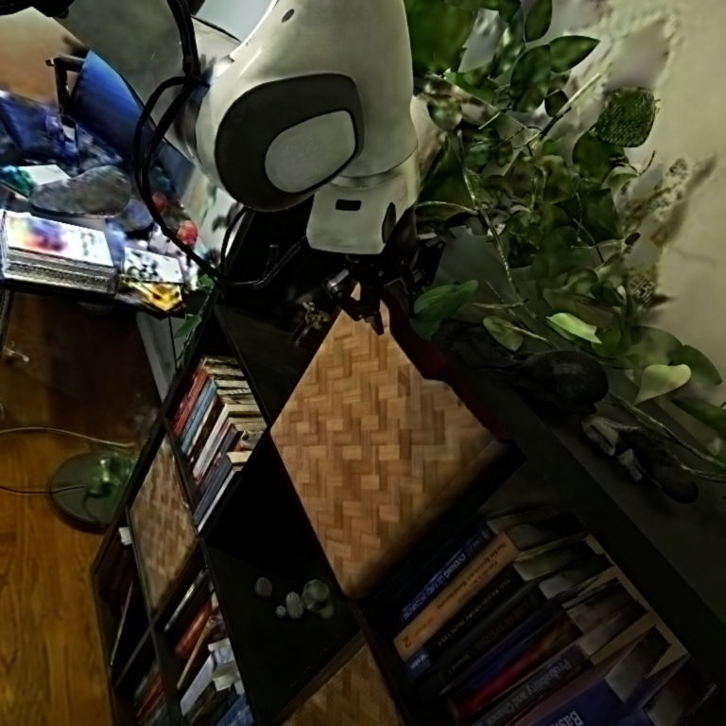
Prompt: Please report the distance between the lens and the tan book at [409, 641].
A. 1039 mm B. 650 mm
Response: B

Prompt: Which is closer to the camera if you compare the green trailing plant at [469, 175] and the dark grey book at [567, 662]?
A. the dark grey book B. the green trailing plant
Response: A

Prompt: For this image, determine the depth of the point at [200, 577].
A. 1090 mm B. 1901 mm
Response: A

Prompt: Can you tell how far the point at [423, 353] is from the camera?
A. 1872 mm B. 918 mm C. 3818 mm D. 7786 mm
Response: B

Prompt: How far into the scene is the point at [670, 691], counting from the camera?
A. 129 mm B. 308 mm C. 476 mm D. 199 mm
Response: C

